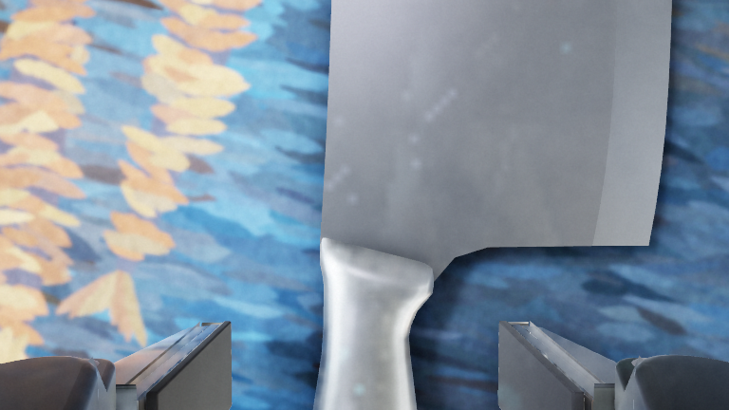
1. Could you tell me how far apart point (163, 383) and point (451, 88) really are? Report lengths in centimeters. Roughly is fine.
The actual distance between point (163, 383) and point (451, 88) is close to 8 centimeters.
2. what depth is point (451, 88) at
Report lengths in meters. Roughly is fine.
The depth of point (451, 88) is 0.10 meters.
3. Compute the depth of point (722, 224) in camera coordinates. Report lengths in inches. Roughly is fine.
The camera sees point (722, 224) at a depth of 4 inches.
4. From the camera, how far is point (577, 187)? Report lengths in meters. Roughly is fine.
The camera sees point (577, 187) at a depth of 0.10 meters.
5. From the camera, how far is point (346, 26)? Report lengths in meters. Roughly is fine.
Point (346, 26) has a depth from the camera of 0.10 meters.
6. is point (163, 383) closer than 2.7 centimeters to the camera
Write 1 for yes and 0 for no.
0
